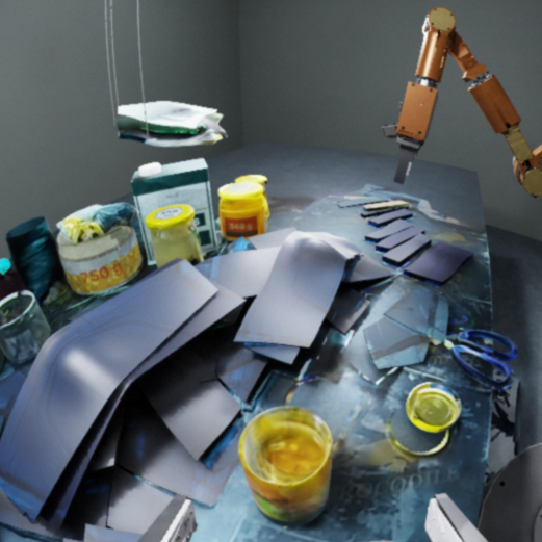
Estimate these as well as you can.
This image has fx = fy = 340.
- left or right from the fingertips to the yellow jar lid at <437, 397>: Right
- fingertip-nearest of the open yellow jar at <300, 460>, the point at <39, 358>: The open yellow jar at <300, 460>
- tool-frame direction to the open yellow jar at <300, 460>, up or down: Down
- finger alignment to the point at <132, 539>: 14 centimeters to the left, then 11 centimeters down
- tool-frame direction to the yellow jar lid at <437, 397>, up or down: Down
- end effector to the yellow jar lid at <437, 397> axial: 23 centimeters
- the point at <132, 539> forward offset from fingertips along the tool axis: 9 centimeters
